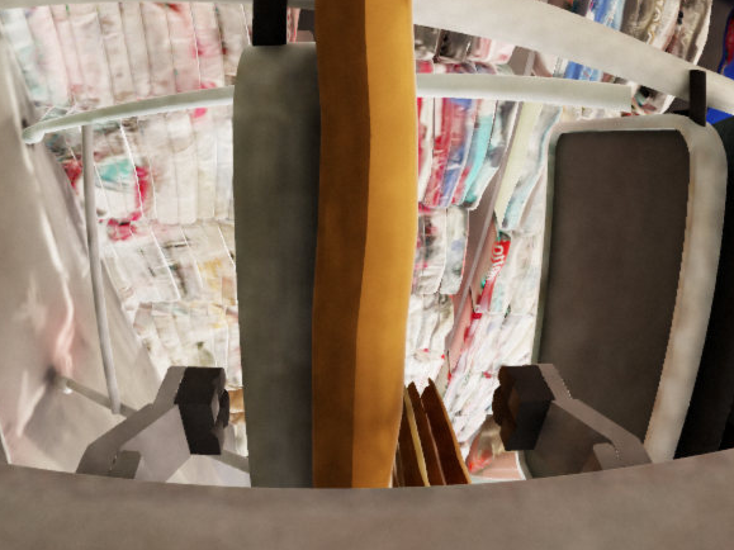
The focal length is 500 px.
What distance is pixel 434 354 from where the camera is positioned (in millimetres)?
1220

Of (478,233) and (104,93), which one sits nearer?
(104,93)

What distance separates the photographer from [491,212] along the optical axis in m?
0.961

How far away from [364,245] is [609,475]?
7.1 centimetres

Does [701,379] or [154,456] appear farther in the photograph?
[701,379]

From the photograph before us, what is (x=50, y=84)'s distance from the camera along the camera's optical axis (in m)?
0.631

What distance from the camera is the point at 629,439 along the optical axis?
0.101 meters

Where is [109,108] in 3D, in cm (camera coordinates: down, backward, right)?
(-21.4, -54.5, -31.6)

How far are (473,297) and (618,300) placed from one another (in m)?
0.756

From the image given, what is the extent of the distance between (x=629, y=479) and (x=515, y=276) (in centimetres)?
98.9

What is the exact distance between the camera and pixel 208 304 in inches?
43.89

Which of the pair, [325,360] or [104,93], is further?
[104,93]

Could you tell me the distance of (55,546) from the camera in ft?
0.200

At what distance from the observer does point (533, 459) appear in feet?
1.721

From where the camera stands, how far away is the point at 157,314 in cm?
111.7

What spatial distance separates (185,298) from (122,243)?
20.4 cm

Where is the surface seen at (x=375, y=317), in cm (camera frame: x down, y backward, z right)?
(1.0, -11.6, 0.2)
